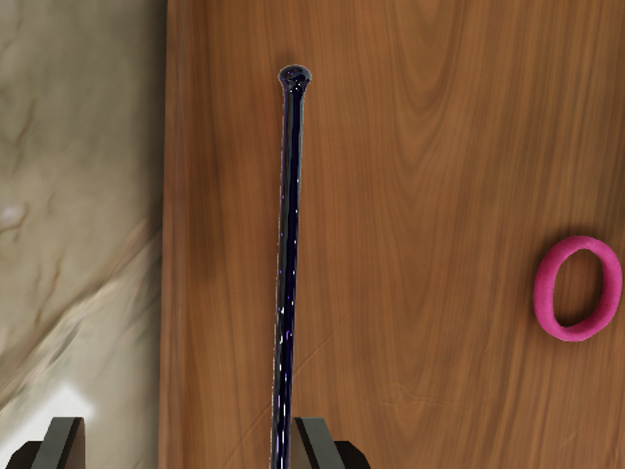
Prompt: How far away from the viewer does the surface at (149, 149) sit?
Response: Its depth is about 7.1 inches.

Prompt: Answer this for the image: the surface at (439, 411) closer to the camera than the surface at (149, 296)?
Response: no

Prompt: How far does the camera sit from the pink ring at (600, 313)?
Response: Close to 11.0 inches.

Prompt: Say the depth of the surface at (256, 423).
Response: Somewhere near 8.6 inches.

